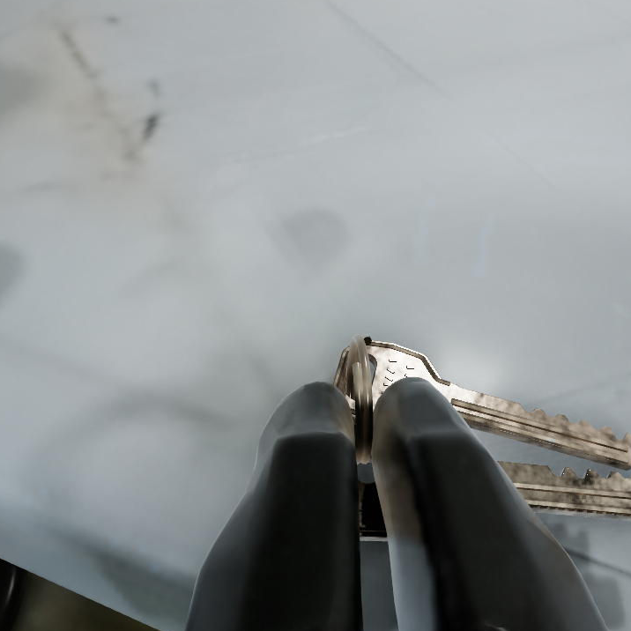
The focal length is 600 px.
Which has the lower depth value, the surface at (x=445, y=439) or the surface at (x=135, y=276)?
The surface at (x=445, y=439).
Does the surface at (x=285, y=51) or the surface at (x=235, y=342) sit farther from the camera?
The surface at (x=285, y=51).
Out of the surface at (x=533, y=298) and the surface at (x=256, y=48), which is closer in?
The surface at (x=533, y=298).
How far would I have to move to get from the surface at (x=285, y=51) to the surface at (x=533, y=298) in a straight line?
14.8 centimeters.
